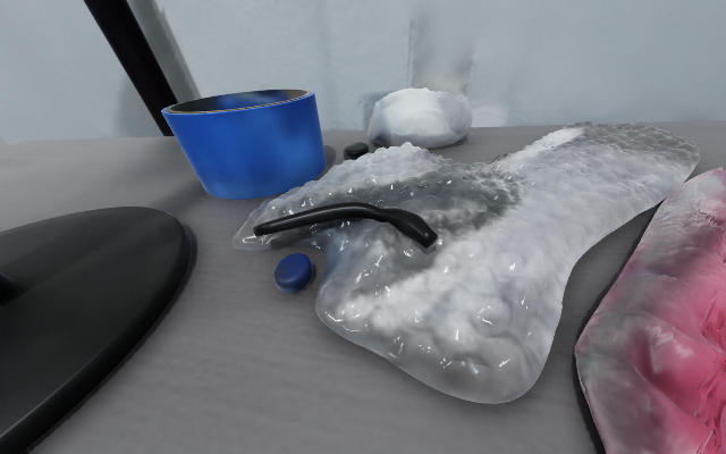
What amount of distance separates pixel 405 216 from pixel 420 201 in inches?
0.78

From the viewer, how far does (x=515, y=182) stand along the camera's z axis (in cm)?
9.5

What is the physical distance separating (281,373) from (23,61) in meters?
0.676

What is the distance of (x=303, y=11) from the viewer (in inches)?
10.90

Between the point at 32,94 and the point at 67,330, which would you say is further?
the point at 32,94

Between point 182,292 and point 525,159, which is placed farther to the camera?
point 525,159

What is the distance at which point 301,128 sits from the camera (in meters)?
0.118

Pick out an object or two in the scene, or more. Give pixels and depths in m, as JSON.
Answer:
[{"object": "black curved rod", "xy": [411, 230], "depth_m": 0.069}, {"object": "blue cap", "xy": [292, 274], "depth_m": 0.069}, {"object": "white lumpy ball", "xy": [405, 123], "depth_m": 0.155}, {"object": "bubble wrap", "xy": [379, 285], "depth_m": 0.060}]

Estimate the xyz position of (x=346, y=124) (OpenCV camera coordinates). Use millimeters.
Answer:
(-26, -164, 353)

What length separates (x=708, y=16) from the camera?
9.40 inches

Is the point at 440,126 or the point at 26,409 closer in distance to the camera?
the point at 26,409

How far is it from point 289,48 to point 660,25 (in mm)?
436

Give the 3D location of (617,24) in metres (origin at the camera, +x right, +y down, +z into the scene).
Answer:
(0.288, -0.229, 0.251)

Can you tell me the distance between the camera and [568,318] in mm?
60

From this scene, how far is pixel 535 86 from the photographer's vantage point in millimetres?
294

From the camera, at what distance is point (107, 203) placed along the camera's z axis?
0.421ft

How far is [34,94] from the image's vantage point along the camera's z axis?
1.267 ft

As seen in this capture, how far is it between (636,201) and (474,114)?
28.9 cm
